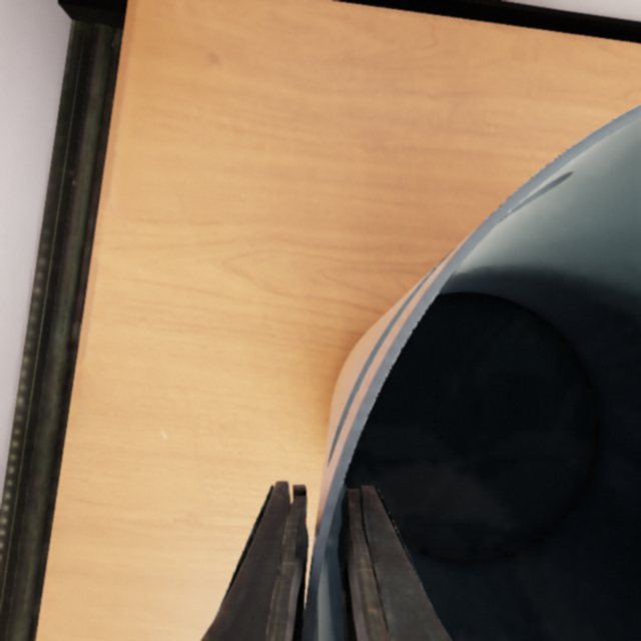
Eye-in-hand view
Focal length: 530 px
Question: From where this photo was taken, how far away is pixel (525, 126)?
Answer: Around 0.39 m.

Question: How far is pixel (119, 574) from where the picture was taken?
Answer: Around 0.38 m.

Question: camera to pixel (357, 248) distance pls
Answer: Around 0.39 m.

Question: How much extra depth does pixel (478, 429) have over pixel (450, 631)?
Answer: Around 0.10 m.

